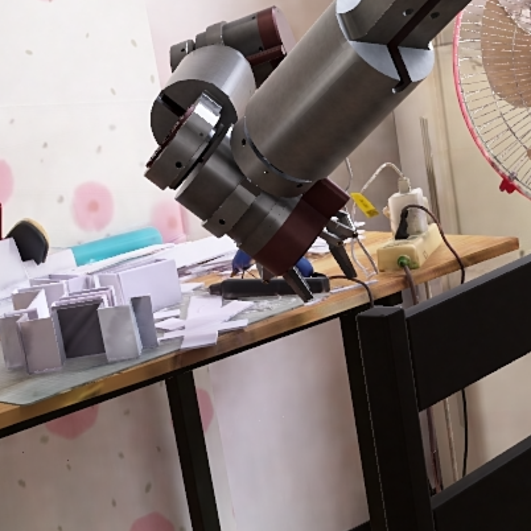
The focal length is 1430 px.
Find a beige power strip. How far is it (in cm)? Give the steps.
Pixel: (395, 247)
Opposite edges: (394, 236), (427, 258)
Apparent size = √((427 - 394)² + (258 - 236)²) = 40 px
Real size ≈ 5.3 cm
Distance from the camera = focal length · real size / apparent size = 1430 · 5.3 / 40 = 189.5 cm
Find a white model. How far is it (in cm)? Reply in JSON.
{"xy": [66, 312], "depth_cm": 159.7}
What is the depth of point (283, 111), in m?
1.012
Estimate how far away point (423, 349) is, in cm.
113.1
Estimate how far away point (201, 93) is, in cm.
114.9
